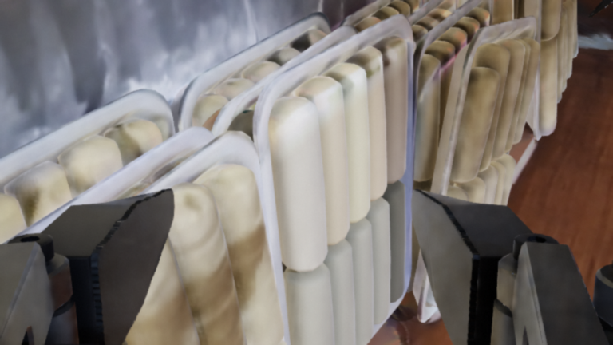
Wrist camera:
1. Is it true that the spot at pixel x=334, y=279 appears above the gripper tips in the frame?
No.
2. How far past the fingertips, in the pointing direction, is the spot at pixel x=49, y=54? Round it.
0.10m.
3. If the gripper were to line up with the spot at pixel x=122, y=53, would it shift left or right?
Left.
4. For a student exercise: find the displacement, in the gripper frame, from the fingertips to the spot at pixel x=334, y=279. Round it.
Right: 0.02m; down: 0.09m; forward: 0.16m.
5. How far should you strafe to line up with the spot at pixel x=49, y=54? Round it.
Left: 0.10m.
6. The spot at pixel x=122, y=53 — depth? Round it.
0.29m.
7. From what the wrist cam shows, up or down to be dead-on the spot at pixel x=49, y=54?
Up.
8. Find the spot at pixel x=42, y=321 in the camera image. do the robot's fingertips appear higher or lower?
Higher.
